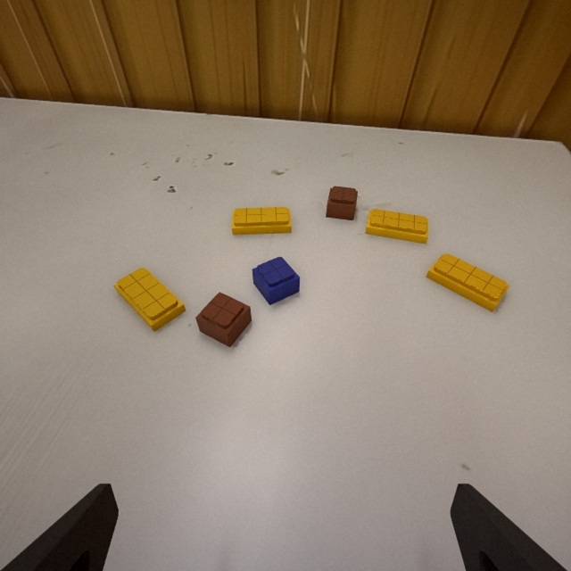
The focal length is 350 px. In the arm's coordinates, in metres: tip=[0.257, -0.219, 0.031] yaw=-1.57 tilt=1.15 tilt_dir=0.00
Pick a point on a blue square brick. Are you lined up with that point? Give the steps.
Blue square brick: at (274, 272)
Where the gripper would land if lowered vertically: (283, 544)
Gap right in the image ≈ -0.010 m
Gap up in the image ≈ 0.189 m
Image right, in the arm's axes = (cos(yaw), sin(yaw)) = (cos(-1.57), sin(-1.57)) = (0.001, -1.000)
Image up, in the arm's axes = (-sin(yaw), cos(yaw)) = (1.000, 0.001)
Move = gap right · image right + gap up · image up = -0.010 · (0.001, -1.000) + 0.189 · (1.000, 0.001) = (0.189, 0.010) m
Target = tip + move = (0.257, -0.219) + (0.189, 0.010) = (0.446, -0.209) m
Length of the move = √(0.189² + 0.010²) = 0.189 m
Lined up (within 0.02 m)? 0.189 ≥ 0.02, so no
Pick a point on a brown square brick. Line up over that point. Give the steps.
Brown square brick: at (220, 310)
Where the gripper would land if lowered vertically: (283, 544)
Gap right in the image ≈ -0.051 m
Gap up in the image ≈ 0.148 m
Image right, in the arm's axes = (cos(yaw), sin(yaw)) = (cos(-1.57), sin(-1.57)) = (0.001, -1.000)
Image up, in the arm's axes = (-sin(yaw), cos(yaw)) = (1.000, 0.001)
Move = gap right · image right + gap up · image up = -0.051 · (0.001, -1.000) + 0.148 · (1.000, 0.001) = (0.148, 0.051) m
Target = tip + move = (0.257, -0.219) + (0.148, 0.051) = (0.405, -0.168) m
Length of the move = √(0.148² + 0.051²) = 0.157 m
Lined up before moving (within 0.02 m)? 0.157 ≥ 0.02, so no
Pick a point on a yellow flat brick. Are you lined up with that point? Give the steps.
Yellow flat brick: at (277, 216)
Where the gripper would land if lowered vertically: (283, 544)
Gap right in the image ≈ -0.009 m
Gap up in the image ≈ 0.283 m
Image right, in the arm's axes = (cos(yaw), sin(yaw)) = (cos(-1.57), sin(-1.57)) = (0.001, -1.000)
Image up, in the arm's axes = (-sin(yaw), cos(yaw)) = (1.000, 0.001)
Move = gap right · image right + gap up · image up = -0.009 · (0.001, -1.000) + 0.283 · (1.000, 0.001) = (0.283, 0.009) m
Target = tip + move = (0.257, -0.219) + (0.283, 0.009) = (0.540, -0.210) m
Length of the move = √(0.283² + 0.009²) = 0.283 m
Lined up (within 0.02 m)? 0.283 ≥ 0.02, so no
